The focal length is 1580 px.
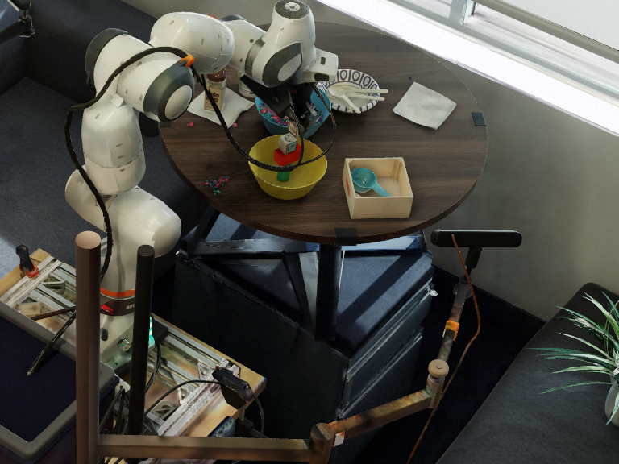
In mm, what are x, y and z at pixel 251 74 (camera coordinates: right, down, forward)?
(-115, -315, 3145)

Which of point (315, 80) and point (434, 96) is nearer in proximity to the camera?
point (315, 80)

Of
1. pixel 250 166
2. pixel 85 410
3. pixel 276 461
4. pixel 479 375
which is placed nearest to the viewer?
pixel 85 410

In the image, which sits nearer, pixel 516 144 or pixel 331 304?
pixel 331 304

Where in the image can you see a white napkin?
[429,109]

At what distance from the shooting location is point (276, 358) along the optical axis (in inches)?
158.22

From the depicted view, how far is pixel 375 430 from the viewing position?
4.32 metres

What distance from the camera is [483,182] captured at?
4.45m

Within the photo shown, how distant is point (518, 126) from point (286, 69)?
1.28 metres

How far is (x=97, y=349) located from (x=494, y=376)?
7.406 ft

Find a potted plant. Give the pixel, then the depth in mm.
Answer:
(613,395), 3907 mm

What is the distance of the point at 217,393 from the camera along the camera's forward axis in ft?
10.58

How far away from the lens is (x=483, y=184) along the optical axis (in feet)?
14.62

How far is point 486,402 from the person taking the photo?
4003 millimetres

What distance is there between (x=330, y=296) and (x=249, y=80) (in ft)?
2.23

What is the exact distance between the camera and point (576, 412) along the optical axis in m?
3.96

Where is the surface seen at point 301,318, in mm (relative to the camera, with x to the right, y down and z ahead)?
(-21, 213, 3864)

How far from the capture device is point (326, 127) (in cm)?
368.4

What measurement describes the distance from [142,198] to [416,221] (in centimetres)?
73.4
